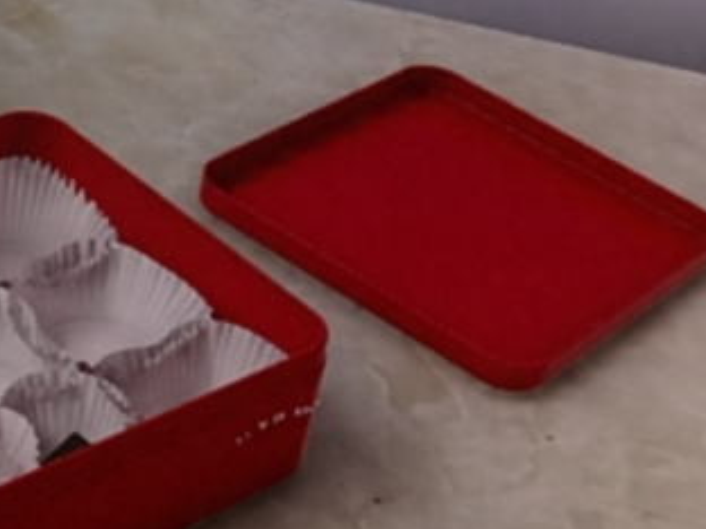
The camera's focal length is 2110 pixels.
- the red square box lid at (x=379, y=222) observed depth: 0.954 m
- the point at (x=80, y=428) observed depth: 0.776 m
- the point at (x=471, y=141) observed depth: 1.032 m
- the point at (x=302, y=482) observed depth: 0.795 m
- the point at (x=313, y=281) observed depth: 0.906 m
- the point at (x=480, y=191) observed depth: 0.995 m
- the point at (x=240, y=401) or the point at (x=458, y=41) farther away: The point at (x=458, y=41)
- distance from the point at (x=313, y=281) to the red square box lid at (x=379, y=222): 0.062 m
